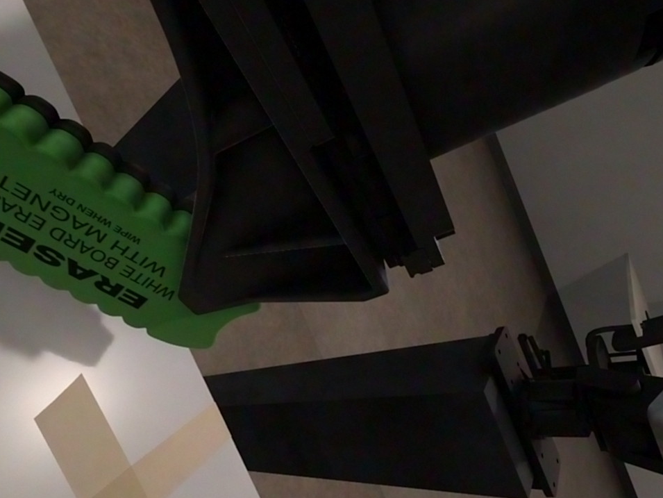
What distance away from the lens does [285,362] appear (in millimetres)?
1252

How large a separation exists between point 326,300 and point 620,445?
438mm

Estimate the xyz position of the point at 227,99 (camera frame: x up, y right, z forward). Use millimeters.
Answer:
(34, -24, 92)

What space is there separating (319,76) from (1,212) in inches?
4.25

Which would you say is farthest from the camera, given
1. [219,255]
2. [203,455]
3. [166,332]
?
[203,455]

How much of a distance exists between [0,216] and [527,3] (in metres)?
0.16

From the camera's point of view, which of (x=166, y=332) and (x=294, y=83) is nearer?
(x=294, y=83)

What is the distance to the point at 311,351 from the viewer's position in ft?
4.42

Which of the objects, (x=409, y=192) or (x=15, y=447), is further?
(x=15, y=447)

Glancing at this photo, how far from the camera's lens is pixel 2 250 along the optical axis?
0.451 feet

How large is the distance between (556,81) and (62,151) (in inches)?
5.22

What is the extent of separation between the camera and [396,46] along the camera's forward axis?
0.08m

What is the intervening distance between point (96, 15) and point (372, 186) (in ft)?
4.36

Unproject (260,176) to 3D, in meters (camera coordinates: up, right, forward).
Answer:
(0.021, -0.020, 0.114)

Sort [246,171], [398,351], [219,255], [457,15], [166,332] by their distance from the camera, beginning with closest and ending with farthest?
[457,15] → [246,171] → [219,255] → [166,332] → [398,351]

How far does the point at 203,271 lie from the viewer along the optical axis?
0.14m

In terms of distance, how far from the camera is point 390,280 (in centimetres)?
183.8

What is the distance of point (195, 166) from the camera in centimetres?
59.2

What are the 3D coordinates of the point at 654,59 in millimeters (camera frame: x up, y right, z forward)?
(45, 76, 94)

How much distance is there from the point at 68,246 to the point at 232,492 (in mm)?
181

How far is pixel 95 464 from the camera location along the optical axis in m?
0.19

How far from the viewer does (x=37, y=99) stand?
4.81 inches
